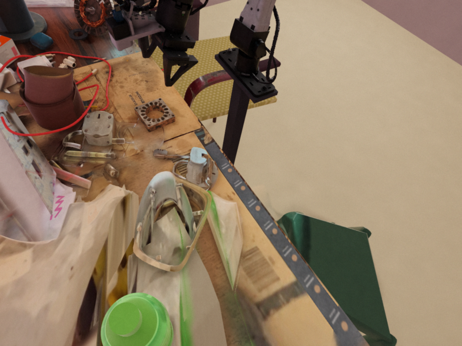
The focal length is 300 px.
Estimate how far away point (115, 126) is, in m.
0.687
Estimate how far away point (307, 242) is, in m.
0.974
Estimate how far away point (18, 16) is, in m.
0.802
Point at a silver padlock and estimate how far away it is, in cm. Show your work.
Pixel: (105, 129)
Edge pixels: (89, 112), (94, 144)
Size in pixels = √((94 - 89)² + (144 - 112)²) = 32 px
Actual size ≈ 7.5 cm
Depth = focal length × actual size / size in pixels = 300 × 7.5 / 32 = 70.3 cm
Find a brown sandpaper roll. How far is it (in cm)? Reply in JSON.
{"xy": [55, 92], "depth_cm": 61.4}
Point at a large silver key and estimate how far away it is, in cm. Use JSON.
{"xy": [196, 156], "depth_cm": 66.7}
